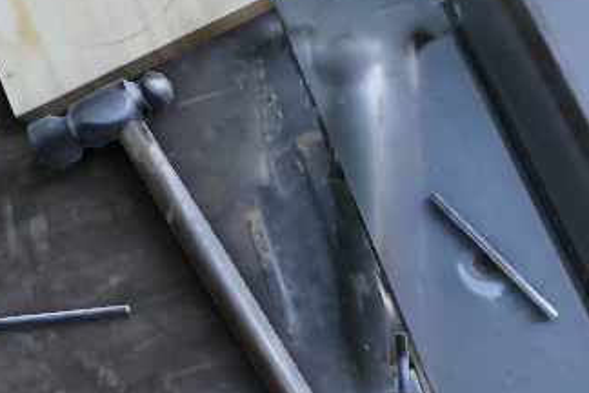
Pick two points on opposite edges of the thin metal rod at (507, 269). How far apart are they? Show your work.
Physical size: about 11.1 cm
Opposite edges: (431, 193), (556, 318)
Size in the image = sqrt((556 - 431)^2 + (318 - 193)^2) = 177 px
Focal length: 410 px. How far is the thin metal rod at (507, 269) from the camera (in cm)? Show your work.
Depth = focal length * physical size / size in the image = 410 * 11.1 / 177 = 25.7 cm
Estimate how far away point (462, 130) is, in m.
0.298
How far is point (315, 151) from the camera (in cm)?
30.2
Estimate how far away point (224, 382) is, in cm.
27.1
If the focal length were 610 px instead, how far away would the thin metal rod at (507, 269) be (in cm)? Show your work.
Depth = focal length * physical size / size in the image = 610 * 11.1 / 177 = 38.3 cm
